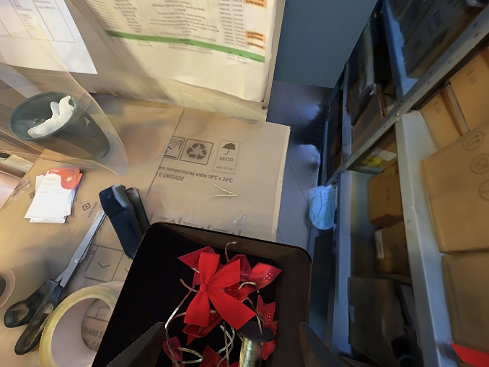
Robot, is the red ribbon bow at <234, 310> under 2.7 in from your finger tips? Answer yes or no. no
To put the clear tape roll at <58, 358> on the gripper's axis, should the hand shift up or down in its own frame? down
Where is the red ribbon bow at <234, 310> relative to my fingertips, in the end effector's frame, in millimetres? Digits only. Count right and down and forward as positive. [-10, 78, 103]
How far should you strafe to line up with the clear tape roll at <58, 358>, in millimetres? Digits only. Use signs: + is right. -232
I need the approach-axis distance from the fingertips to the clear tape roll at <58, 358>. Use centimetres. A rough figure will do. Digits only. 10
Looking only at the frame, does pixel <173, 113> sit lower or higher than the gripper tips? higher
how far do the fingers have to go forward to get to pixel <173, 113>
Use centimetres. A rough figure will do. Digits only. 32
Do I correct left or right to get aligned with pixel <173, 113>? left
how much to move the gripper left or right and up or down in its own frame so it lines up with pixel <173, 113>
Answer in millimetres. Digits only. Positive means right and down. [-170, -226]
